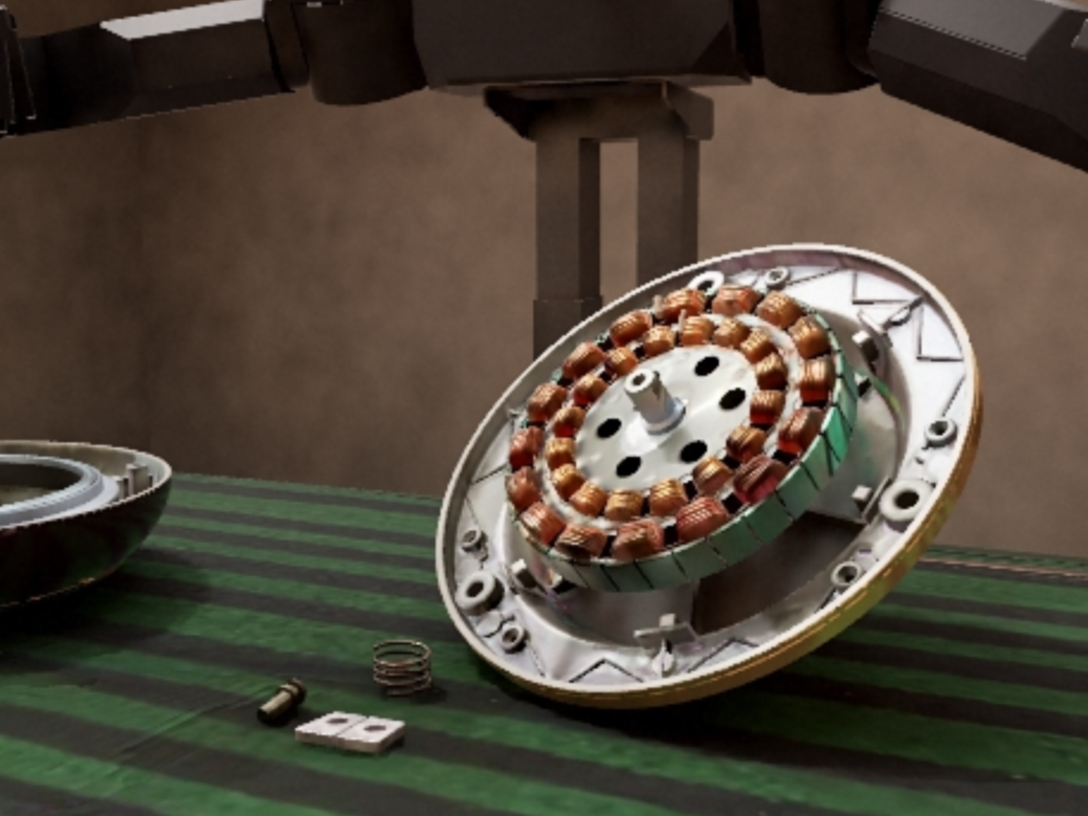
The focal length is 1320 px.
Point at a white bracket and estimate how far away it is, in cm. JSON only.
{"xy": [353, 729], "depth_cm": 38.4}
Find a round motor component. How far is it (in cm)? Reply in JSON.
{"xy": [591, 505], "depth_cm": 43.0}
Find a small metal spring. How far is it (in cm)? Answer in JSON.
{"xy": [394, 667], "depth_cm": 41.7}
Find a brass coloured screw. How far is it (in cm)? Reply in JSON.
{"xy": [296, 693], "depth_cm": 40.6}
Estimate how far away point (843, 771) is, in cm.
36.2
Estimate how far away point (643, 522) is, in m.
0.407
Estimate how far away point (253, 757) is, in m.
0.375
